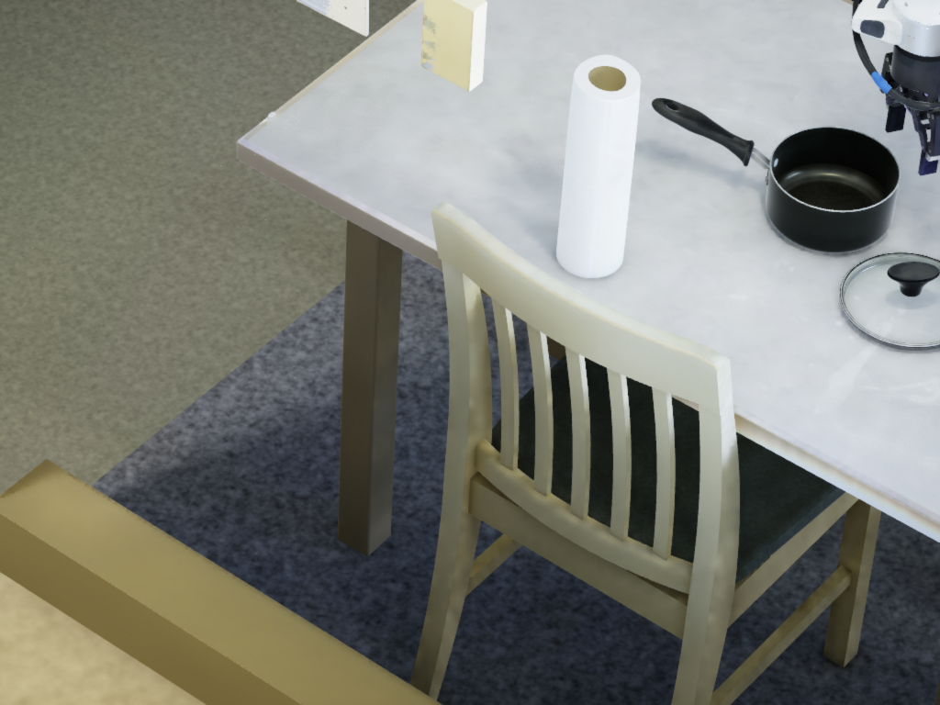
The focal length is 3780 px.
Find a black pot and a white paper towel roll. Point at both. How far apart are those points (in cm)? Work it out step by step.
Black pot: pixel (831, 189), depth ~ 480.0 cm
White paper towel roll: pixel (591, 233), depth ~ 461.4 cm
Offset across the image ~ 31.6 cm
Depth offset = 480.0 - 461.4 = 18.6 cm
Straight-line distance = sqrt(offset across the image**2 + depth offset**2) = sqrt(31.6**2 + 18.6**2) = 36.7 cm
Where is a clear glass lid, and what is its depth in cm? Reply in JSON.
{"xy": [897, 303], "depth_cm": 461.5}
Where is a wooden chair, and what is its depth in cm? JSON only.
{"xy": [713, 524], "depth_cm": 460.3}
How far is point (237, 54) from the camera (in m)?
6.141
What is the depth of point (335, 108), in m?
4.879
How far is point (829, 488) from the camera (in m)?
4.872
